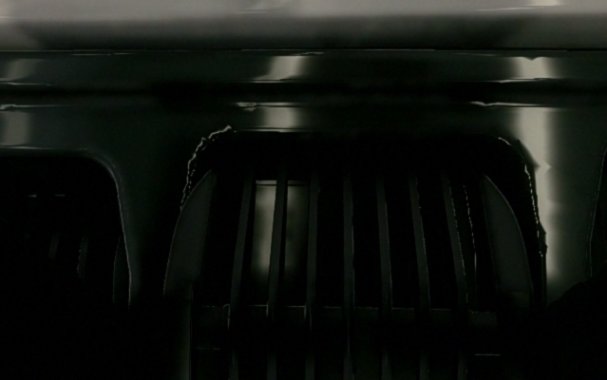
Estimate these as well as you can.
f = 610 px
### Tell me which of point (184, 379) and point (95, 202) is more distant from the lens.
point (95, 202)

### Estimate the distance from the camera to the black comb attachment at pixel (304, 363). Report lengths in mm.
77 mm

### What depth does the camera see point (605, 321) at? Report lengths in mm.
60 mm

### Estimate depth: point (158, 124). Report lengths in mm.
93 mm

